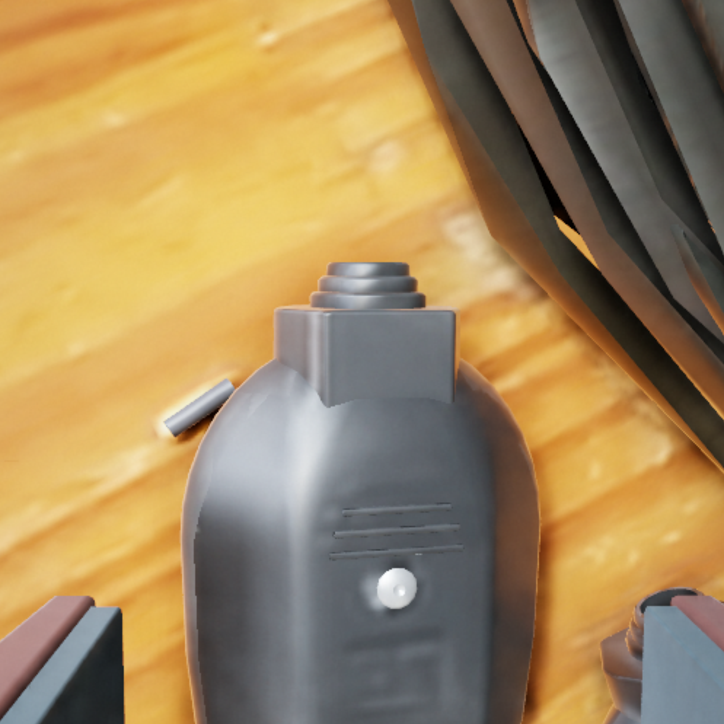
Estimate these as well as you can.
The camera is separated from the small grey cylinder @ (181, 420) by 141 millimeters.
Between point (479, 185) and the black plug @ (334, 449), the nearer to the camera turns out to be the black plug @ (334, 449).
In camera coordinates, point (286, 238) has a depth of 146 millimeters.
Of point (621, 497) and point (292, 692), the more distant from the viewpoint is point (621, 497).
The real-world distance between the small grey cylinder @ (181, 420) and the black plug @ (334, 449) is approximately 24 millimeters.
The range from the camera to point (19, 654) is 96 millimeters.
The distance between the lens and point (656, 708) is 111 millimeters.
The distance from the camera to point (391, 491) is 127 millimeters.
